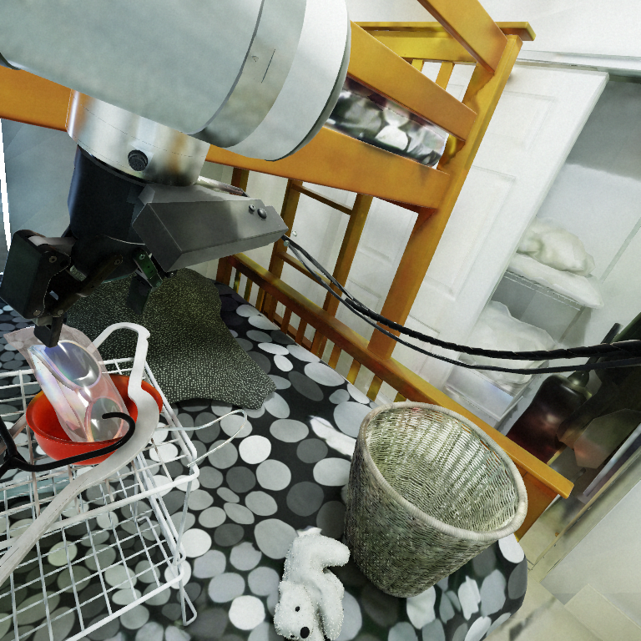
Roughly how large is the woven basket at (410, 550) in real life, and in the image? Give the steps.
True span ~ 33.6 cm
Opposite edges: (344, 536), (491, 439)
Span in pixels = sqrt((491 - 344)**2 + (536 - 439)**2) = 176 px
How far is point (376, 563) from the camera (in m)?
0.631
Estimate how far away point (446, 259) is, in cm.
180.3
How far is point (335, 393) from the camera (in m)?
1.114
